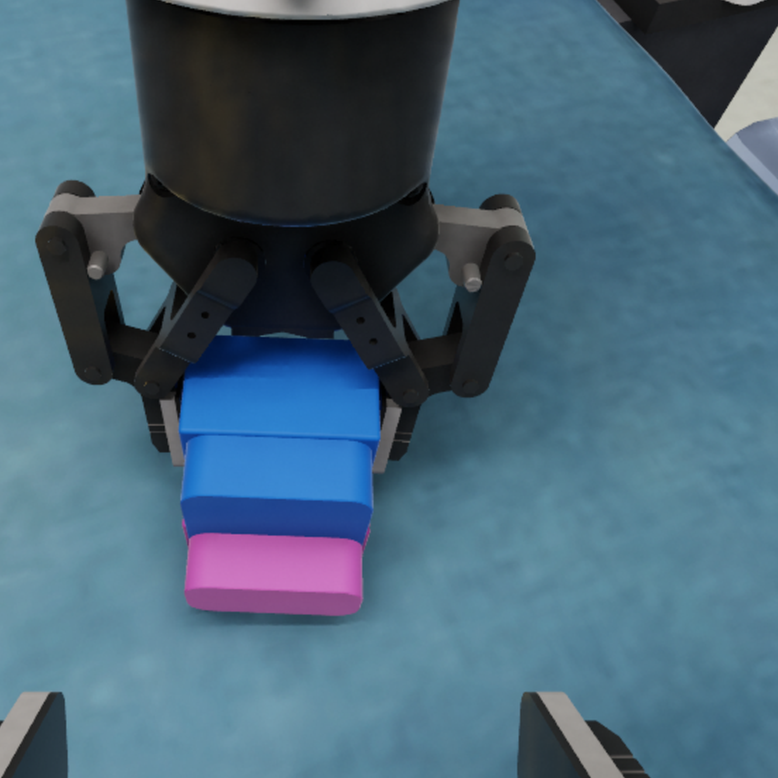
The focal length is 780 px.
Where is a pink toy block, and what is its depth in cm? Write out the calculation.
Position in the image: (213, 570)
Edge pixels: (186, 565), (362, 572)
Size in pixels = √((362 - 186)² + (572 - 565)²) = 176 px
Physical size ≈ 5.8 cm
Distance from the camera = focal length × physical size / size in pixels = 780 × 5.8 / 176 = 25.7 cm
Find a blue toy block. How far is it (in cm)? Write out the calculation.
Position in the image: (295, 440)
Edge pixels: (179, 435), (379, 443)
Size in pixels = √((379 - 179)² + (443 - 435)²) = 200 px
Physical size ≈ 6.2 cm
Distance from the camera = focal length × physical size / size in pixels = 780 × 6.2 / 200 = 24.2 cm
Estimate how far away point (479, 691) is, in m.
0.277
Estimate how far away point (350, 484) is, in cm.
23.3
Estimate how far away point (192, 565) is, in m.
0.254
